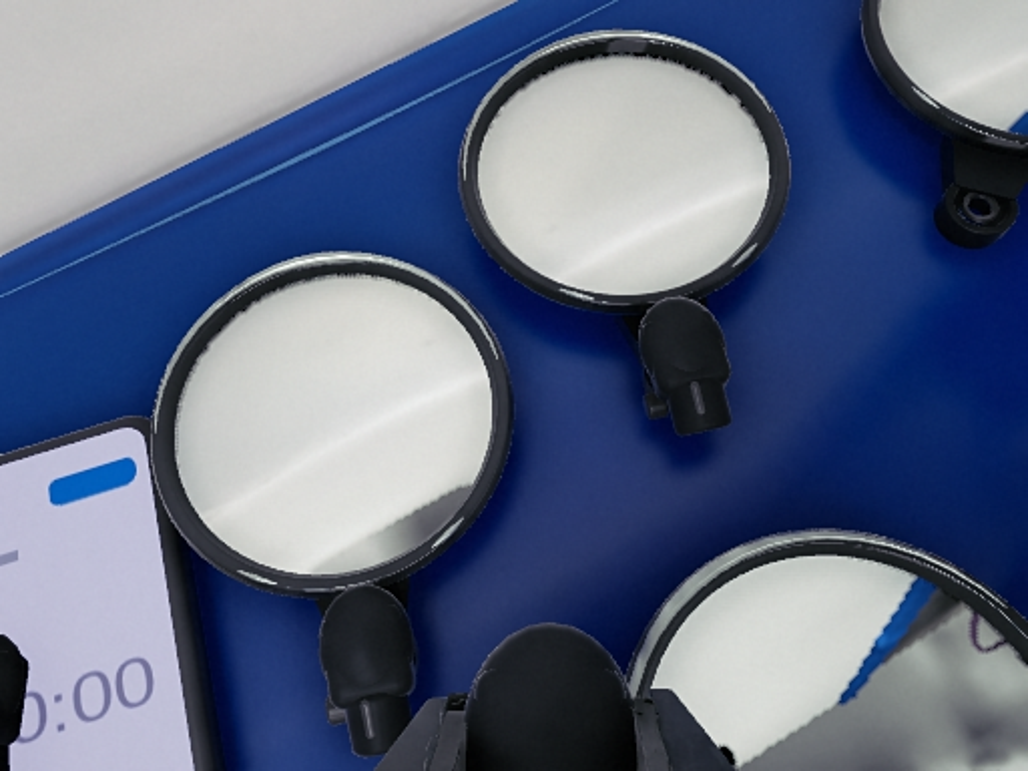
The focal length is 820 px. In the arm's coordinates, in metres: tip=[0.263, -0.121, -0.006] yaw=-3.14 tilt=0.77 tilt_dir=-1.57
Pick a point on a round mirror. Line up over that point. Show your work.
Round mirror: pixel (398, 430)
Where the gripper would land: (559, 719)
Offset right in the picture ≈ -0.034 m
Offset up in the picture ≈ 0.059 m
Picture right, in the arm's axes = (cos(yaw), sin(yaw)) = (cos(-3.14), sin(-3.14)) = (-1.000, -0.002)
Picture up, in the arm's axes = (-sin(yaw), cos(yaw)) = (0.002, -1.000)
Move = offset right * picture right + offset up * picture up = -0.034 * (-1.000, -0.002) + 0.059 * (0.002, -1.000) = (0.034, -0.059) m
New position = tip + move = (0.263, -0.121) + (0.034, -0.059) = (0.297, -0.180) m
Length of the move = sqrt(0.034^2 + (-0.059)^2) = 0.068 m
Lined up before the move (within 0.02 m)? 0.068 >= 0.02, so no
